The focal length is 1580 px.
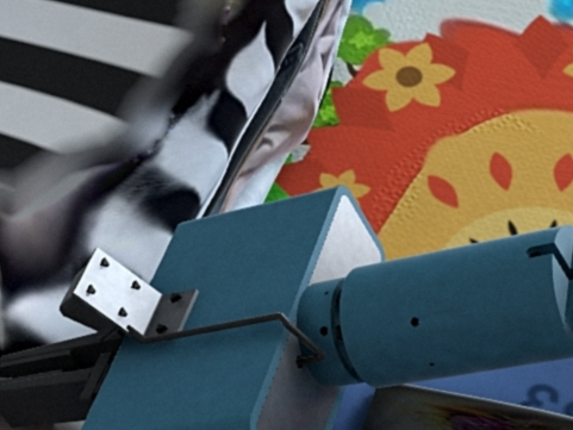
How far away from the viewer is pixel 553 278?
0.554m

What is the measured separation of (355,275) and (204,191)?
7.56 inches

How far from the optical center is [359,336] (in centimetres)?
59.2

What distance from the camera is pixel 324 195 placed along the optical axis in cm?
66.0

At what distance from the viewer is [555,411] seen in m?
0.822

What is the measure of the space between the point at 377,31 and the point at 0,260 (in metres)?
0.341

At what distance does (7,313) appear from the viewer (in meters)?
0.723

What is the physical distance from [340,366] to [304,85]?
1.086 feet

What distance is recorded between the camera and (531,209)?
0.904m

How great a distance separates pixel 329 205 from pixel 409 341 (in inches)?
3.57

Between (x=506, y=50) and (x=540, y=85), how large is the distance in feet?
0.106

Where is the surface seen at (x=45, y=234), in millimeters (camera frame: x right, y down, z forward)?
(-114, 9, 749)

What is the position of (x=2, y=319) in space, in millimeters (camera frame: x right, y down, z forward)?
(-129, 48, 721)

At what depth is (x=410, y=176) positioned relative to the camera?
3.015ft

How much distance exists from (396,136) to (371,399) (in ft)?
0.606

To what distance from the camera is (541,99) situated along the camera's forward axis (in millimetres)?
946

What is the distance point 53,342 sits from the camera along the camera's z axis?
0.720 m

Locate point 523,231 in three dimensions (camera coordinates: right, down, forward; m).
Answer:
(0.134, 0.009, 0.895)
